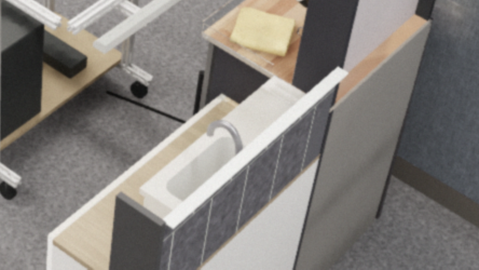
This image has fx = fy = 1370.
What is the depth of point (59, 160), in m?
3.041
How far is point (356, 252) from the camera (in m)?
2.933
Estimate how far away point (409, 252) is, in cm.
294.8
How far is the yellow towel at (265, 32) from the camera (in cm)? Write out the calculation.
Physical size ≈ 10.4 cm
Endpoints: (236, 24), (291, 39)
Apparent size = √((291 − 236)² + (39 − 24)²) = 57 px
Distance from the camera = focal length × physical size ÷ apparent size = 1370 × 10.4 ÷ 57 = 250.0 cm
